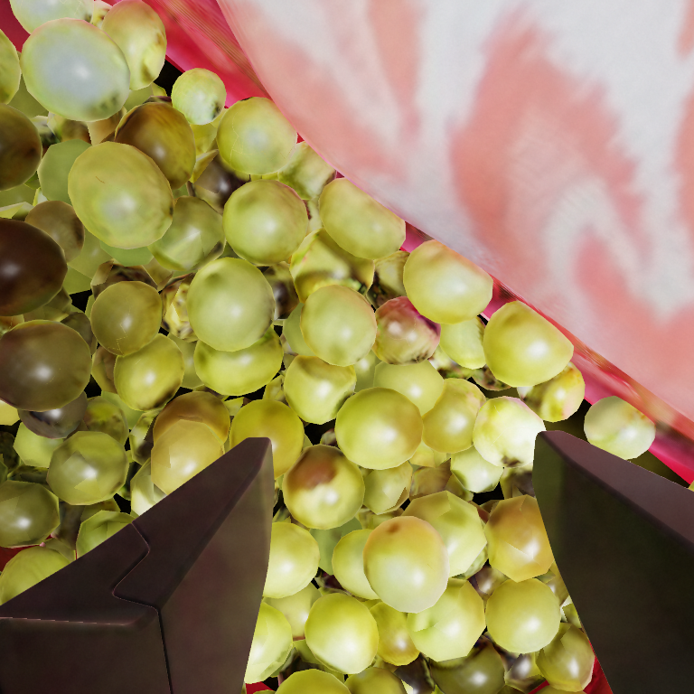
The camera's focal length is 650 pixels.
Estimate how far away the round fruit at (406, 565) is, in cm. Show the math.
Physical size ≈ 3.3 cm
Opposite edges: (385, 521), (428, 608)
Apparent size = √((428 - 385)² + (608 - 521)²) = 97 px
Depth = focal length × physical size / apparent size = 650 × 3.3 / 97 = 22.1 cm
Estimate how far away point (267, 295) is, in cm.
22.6
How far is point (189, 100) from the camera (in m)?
0.238
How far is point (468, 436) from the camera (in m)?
0.257
